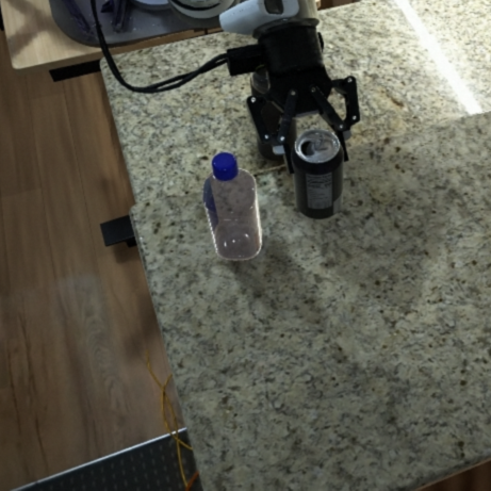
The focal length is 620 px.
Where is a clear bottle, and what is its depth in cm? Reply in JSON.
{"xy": [232, 203], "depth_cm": 75.2}
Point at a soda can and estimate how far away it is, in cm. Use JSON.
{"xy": [309, 153], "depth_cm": 76.8}
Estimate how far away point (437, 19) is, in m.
1.338
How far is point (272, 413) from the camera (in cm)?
74.9
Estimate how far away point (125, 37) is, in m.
1.329
